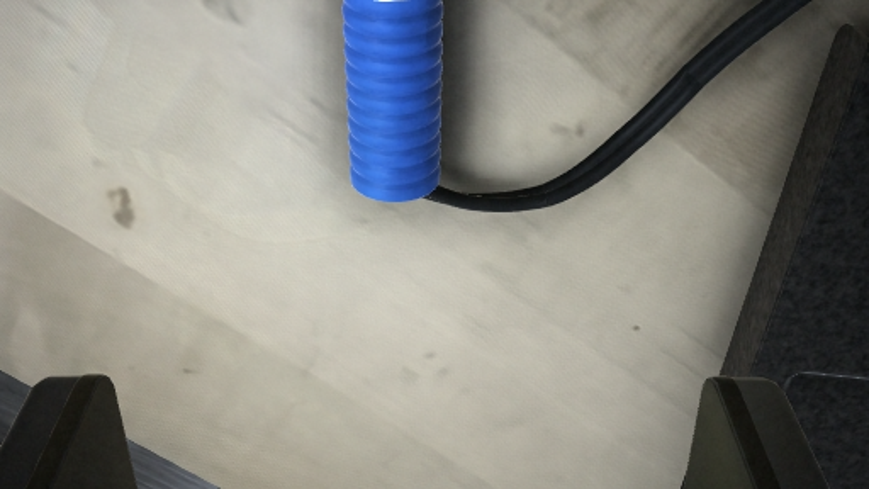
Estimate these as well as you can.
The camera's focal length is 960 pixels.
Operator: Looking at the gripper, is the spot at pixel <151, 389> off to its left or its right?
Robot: Left.
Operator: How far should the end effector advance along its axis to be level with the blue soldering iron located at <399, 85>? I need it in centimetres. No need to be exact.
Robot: About 8 cm.
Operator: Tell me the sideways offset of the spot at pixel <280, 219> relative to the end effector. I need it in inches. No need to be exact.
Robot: Left: 1 in.
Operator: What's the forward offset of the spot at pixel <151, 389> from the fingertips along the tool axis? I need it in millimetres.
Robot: About 97 mm.
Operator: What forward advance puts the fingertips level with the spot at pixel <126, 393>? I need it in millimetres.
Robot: About 97 mm.
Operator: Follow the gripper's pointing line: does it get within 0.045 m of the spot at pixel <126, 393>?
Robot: No.
